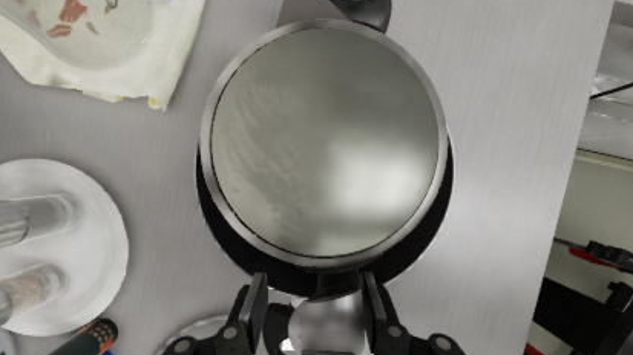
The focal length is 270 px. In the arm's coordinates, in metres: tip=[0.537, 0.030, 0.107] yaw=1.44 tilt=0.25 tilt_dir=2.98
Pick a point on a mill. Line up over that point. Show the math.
Mill: pixel (32, 291)
Spot straight below the gripper: (313, 221)
Gap right in the image ≈ -0.328 m
Gap up in the image ≈ -0.077 m
Image right, in the arm's axes = (cos(yaw), sin(yaw)) = (cos(1.44), sin(1.44)) = (0.130, 0.991)
Image up, in the arm's axes = (-sin(yaw), cos(yaw)) = (-0.991, 0.130)
Move = gap right × image right + gap up × image up = -0.328 × (0.130, 0.991) + (-0.077) × (-0.991, 0.130) = (0.034, -0.335) m
Goal = tip + move = (0.537, 0.030) + (0.034, -0.335) = (0.571, -0.305) m
Distance to move = √(0.034² + (-0.335)²) = 0.337 m
Already lined up (within 0.02 m)? 0.337 ≥ 0.02, so no
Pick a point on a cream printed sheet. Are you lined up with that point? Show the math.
Cream printed sheet: pixel (170, 49)
Spot straight below the gripper: (313, 221)
Gap right in the image ≈ -0.182 m
Gap up in the image ≈ 0.217 m
Image right, in the arm's axes = (cos(yaw), sin(yaw)) = (cos(1.44), sin(1.44)) = (0.130, 0.991)
Image up, in the arm's axes = (-sin(yaw), cos(yaw)) = (-0.991, 0.130)
Move = gap right × image right + gap up × image up = -0.182 × (0.130, 0.991) + 0.217 × (-0.991, 0.130) = (-0.239, -0.152) m
Goal = tip + move = (0.537, 0.030) + (-0.239, -0.152) = (0.298, -0.122) m
Distance to move = √((-0.239)² + (-0.152)²) = 0.283 m
Lined up (within 0.02 m)? 0.283 ≥ 0.02, so no
